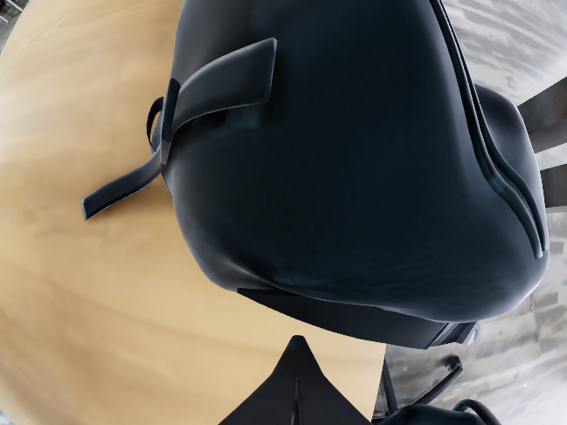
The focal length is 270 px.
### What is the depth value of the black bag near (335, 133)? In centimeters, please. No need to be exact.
6

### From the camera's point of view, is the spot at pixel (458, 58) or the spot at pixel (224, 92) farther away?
spot at pixel (224, 92)

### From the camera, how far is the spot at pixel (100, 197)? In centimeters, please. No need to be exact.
23

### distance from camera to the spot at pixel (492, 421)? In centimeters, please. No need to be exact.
37

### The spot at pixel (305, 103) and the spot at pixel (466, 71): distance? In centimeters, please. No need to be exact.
5

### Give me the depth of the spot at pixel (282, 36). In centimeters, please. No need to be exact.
7

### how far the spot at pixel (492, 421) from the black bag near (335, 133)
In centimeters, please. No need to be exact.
80

